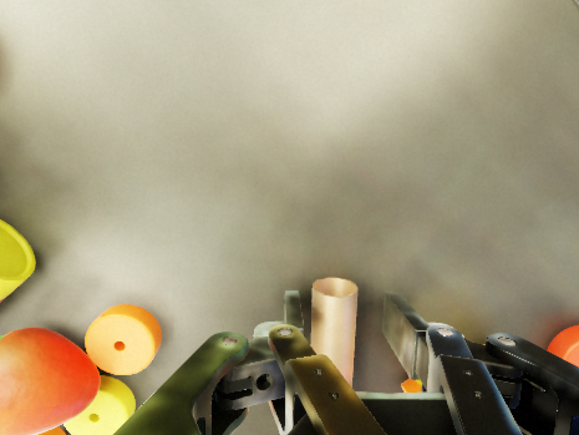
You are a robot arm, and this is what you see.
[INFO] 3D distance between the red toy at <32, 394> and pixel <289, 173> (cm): 14.1
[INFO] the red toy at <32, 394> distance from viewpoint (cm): 13.8
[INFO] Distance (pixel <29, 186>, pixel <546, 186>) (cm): 24.3
